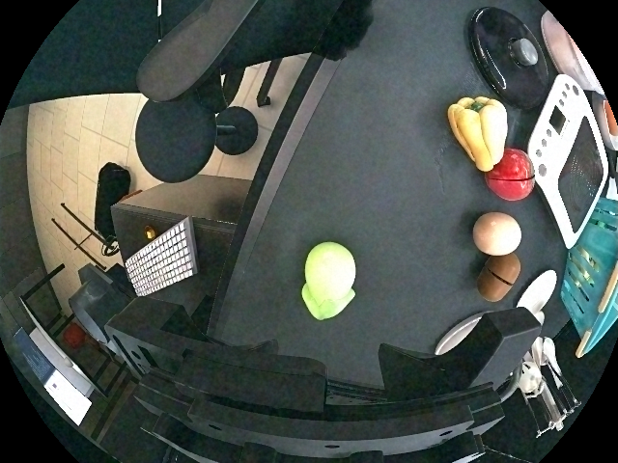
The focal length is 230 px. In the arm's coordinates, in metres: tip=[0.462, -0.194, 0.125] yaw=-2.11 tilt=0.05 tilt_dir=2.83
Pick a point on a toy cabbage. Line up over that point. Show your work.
Toy cabbage: pixel (330, 258)
Going straight down, the gripper lands at: (329, 302)
Gap right in the picture ≈ -0.001 m
Gap up in the picture ≈ 0.044 m
Picture right, in the arm's axes = (cos(yaw), sin(yaw)) = (cos(-2.11), sin(-2.11)) = (-0.513, -0.858)
Picture up, in the arm's axes = (-sin(yaw), cos(yaw)) = (0.858, -0.513)
Move = gap right × picture right + gap up × picture up = -0.001 × (-0.513, -0.858) + 0.044 × (0.858, -0.513) = (0.038, -0.022) m
New position = tip + move = (0.462, -0.194) + (0.038, -0.022) = (0.500, -0.216) m
Distance to move = √(0.038² + (-0.022)²) = 0.044 m
Lined up before the move (within 0.02 m)? 0.044 ≥ 0.02, so no
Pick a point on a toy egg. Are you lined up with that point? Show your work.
Toy egg: pixel (503, 240)
Going straight down, the gripper lands at: (329, 302)
Gap right in the picture ≈ 0.158 m
Gap up in the picture ≈ 0.064 m
Picture right, in the arm's axes = (cos(yaw), sin(yaw)) = (cos(-2.11), sin(-2.11)) = (-0.513, -0.858)
Picture up, in the arm's axes = (-sin(yaw), cos(yaw)) = (0.858, -0.513)
Move = gap right × picture right + gap up × picture up = 0.158 × (-0.513, -0.858) + 0.064 × (0.858, -0.513) = (-0.026, -0.168) m
New position = tip + move = (0.462, -0.194) + (-0.026, -0.168) = (0.436, -0.362) m
Distance to move = √((-0.026)² + (-0.168)²) = 0.170 m
Lined up (within 0.02 m)? 0.170 ≥ 0.02, so no
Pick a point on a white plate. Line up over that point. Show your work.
White plate: pixel (532, 296)
Going straight down, the gripper lands at: (329, 302)
Gap right in the picture ≈ 0.331 m
Gap up in the picture ≈ -0.055 m (measured parallel to the ground, though from here the point appears above the landing spot)
Picture right, in the arm's axes = (cos(yaw), sin(yaw)) = (cos(-2.11), sin(-2.11)) = (-0.513, -0.858)
Picture up, in the arm's axes = (-sin(yaw), cos(yaw)) = (0.858, -0.513)
Move = gap right × picture right + gap up × picture up = 0.331 × (-0.513, -0.858) + (-0.055) × (0.858, -0.513) = (-0.217, -0.256) m
New position = tip + move = (0.462, -0.194) + (-0.217, -0.256) = (0.245, -0.450) m
Distance to move = √((-0.217)² + (-0.256)²) = 0.336 m
Lined up before the move (within 0.02 m)? 0.336 ≥ 0.02, so no
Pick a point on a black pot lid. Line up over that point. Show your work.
Black pot lid: pixel (517, 85)
Going straight down, the gripper lands at: (329, 302)
Gap right in the picture ≈ 0.176 m
Gap up in the picture ≈ 0.209 m
Picture right, in the arm's axes = (cos(yaw), sin(yaw)) = (cos(-2.11), sin(-2.11)) = (-0.513, -0.858)
Picture up, in the arm's axes = (-sin(yaw), cos(yaw)) = (0.858, -0.513)
Move = gap right × picture right + gap up × picture up = 0.176 × (-0.513, -0.858) + 0.209 × (0.858, -0.513) = (0.089, -0.258) m
New position = tip + move = (0.462, -0.194) + (0.089, -0.258) = (0.551, -0.452) m
Distance to move = √(0.089² + (-0.258)²) = 0.273 m
Lined up before the move (within 0.02 m)? 0.273 ≥ 0.02, so no
